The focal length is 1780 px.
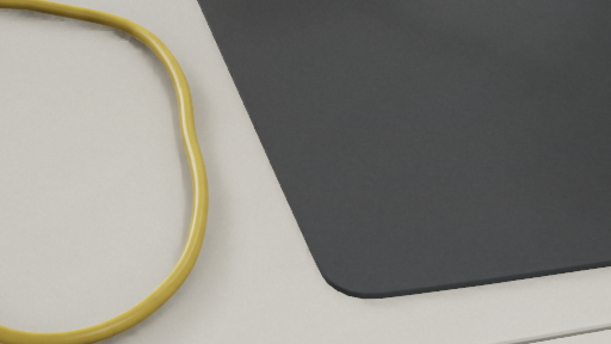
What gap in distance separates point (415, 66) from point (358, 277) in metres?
0.109

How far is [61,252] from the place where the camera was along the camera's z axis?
43.4cm

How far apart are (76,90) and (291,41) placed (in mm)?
68

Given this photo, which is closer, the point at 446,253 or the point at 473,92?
the point at 446,253

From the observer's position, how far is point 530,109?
0.501m

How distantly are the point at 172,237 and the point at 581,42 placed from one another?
0.160 meters

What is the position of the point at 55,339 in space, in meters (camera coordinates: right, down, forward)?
(-0.056, 0.037, 0.398)

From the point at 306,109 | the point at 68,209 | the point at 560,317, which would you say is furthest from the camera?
the point at 306,109

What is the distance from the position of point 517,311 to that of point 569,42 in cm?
13.8

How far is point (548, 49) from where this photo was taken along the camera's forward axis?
532mm

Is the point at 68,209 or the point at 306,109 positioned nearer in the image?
the point at 68,209

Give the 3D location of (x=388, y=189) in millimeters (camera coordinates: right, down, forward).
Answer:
(22, 5, 462)

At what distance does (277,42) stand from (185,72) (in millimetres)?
32

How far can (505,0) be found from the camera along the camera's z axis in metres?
0.559

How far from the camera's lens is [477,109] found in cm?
50.0

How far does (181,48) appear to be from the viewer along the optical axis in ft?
1.722

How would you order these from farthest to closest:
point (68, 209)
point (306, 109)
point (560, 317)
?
point (306, 109)
point (68, 209)
point (560, 317)

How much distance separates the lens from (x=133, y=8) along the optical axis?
1.787 feet

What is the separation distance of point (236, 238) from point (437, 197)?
5.5cm

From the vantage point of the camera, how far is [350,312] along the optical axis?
41.9 cm

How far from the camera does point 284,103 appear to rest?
1.632ft

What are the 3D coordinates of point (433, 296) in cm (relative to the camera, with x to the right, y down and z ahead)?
(3.1, 3.0, 42.6)
